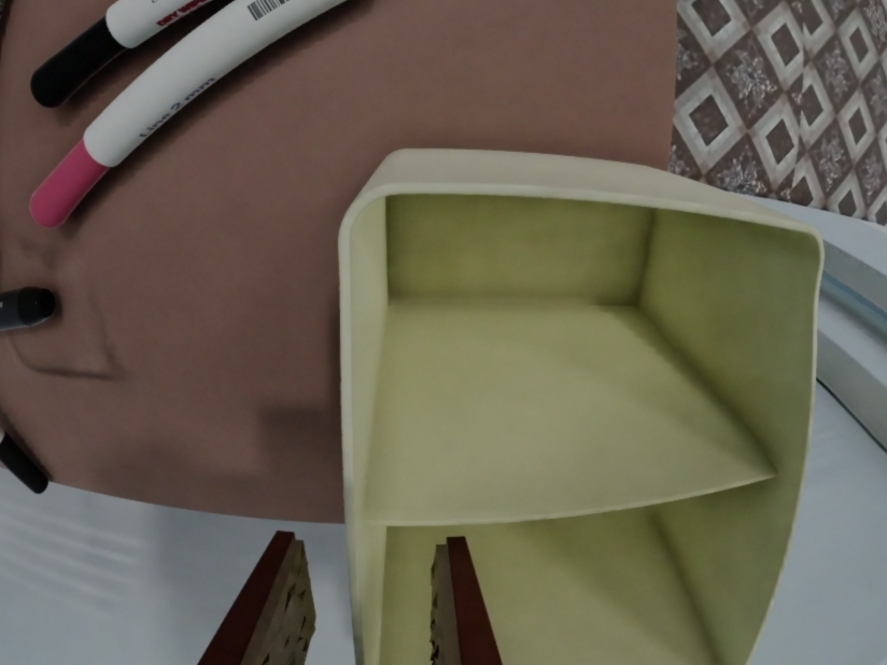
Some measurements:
| fingertips to the spot at [152, 69] along approach axis | 0.028 meters |
| fingertips to the spot at [222, 213] along approach axis | 0.059 meters |
| fingertips to the spot at [505, 419] along approach axis | 0.016 meters |
| finger alignment to the spot at [152, 69] | Left 0.061 meters, up 0.116 meters |
| horizontal and vertical gripper correction for the spot at [505, 419] | Right 0.027 meters, up 0.029 meters |
